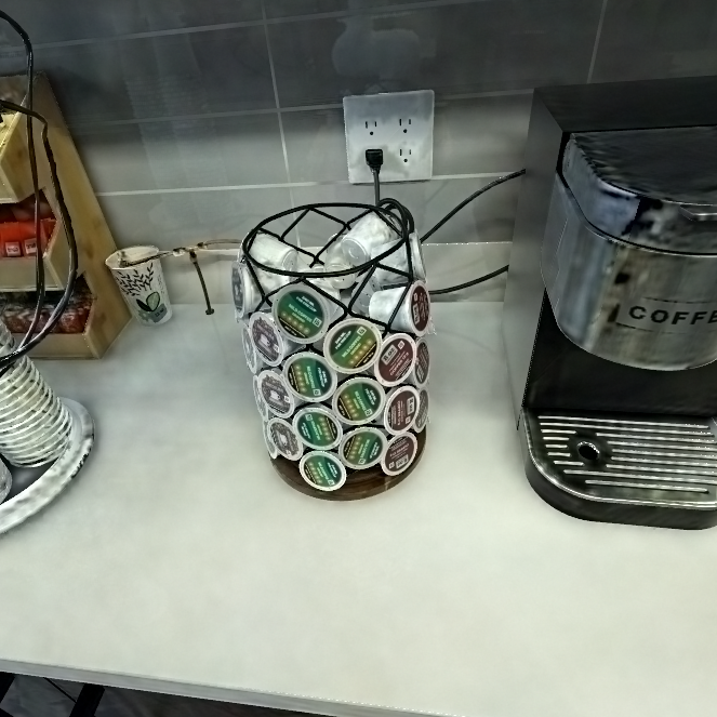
- nearer to lens (the paper cup at pixel x=144, y=284 / the drip plate at pixel x=660, y=466): the drip plate
- camera-to-pixel x=79, y=254 distance: 28.3 inches
- dist pixel x=9, y=552 to the paper cup at pixel x=144, y=284: 17.1 inches
- pixel x=49, y=368 depth value: 30.0 inches
- pixel x=479, y=235 distance from viewpoint: 30.0 inches
